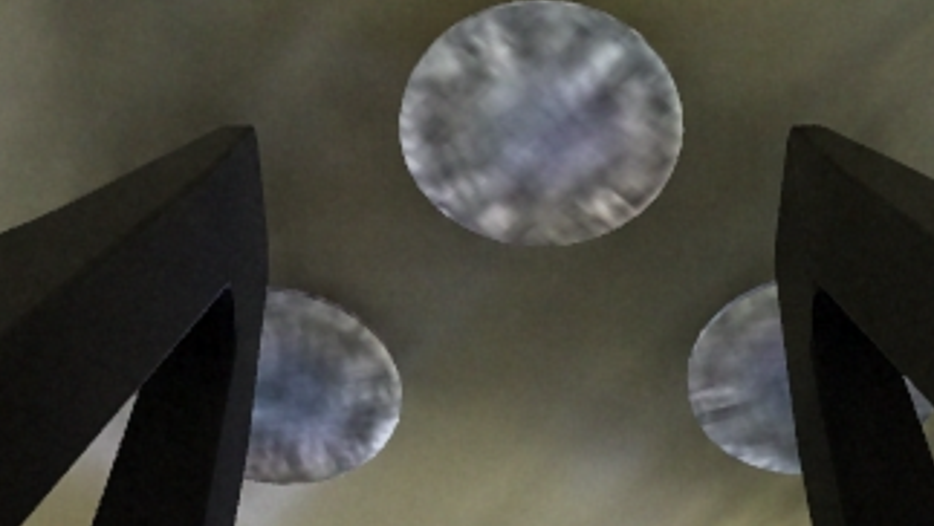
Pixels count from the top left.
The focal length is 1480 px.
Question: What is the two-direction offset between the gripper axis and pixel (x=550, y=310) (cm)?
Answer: You'd move 0.3cm to the right and 2.2cm down.

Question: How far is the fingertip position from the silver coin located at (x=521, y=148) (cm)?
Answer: The gap is 1.0cm.

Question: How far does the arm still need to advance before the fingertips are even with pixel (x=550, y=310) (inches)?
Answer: About 0.5in along the axis.

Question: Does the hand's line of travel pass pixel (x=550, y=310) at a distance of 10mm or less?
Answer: Nope

